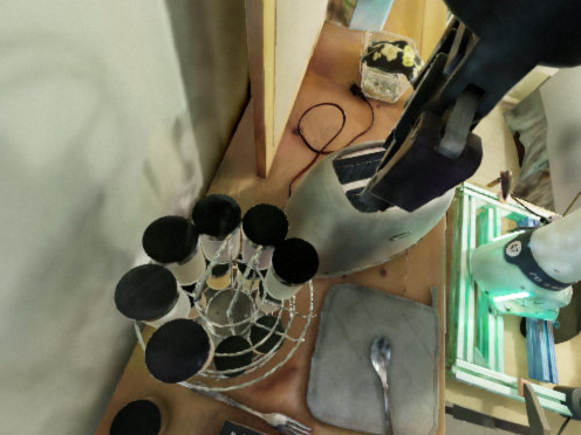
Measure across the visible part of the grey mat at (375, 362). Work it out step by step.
Physical span: about 21.5 cm
Edges: (311, 360), (439, 365)
Span in the image = sqrt((439 - 311)^2 + (365 - 360)^2) = 128 px
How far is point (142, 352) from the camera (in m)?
0.41
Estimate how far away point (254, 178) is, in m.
0.57
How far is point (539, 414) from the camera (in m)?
0.53
